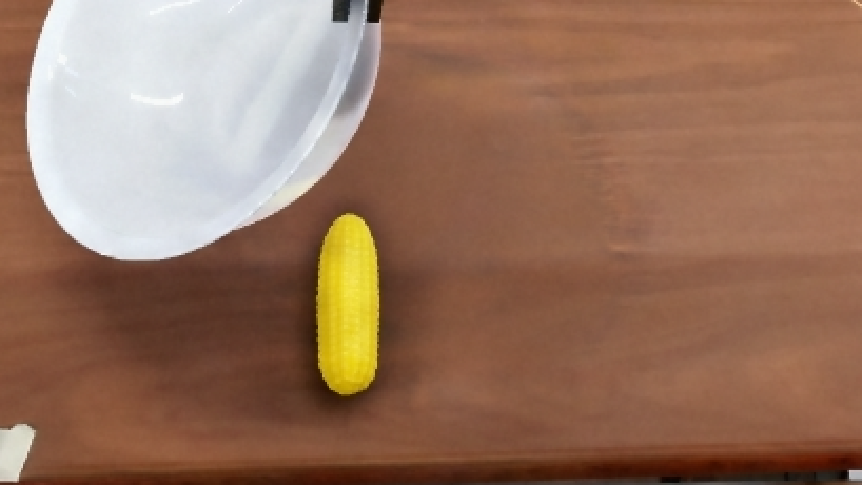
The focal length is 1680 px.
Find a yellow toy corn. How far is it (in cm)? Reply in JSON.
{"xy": [342, 317], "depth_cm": 81.2}
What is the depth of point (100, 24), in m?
0.848
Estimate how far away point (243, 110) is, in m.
0.833
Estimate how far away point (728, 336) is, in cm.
83.9
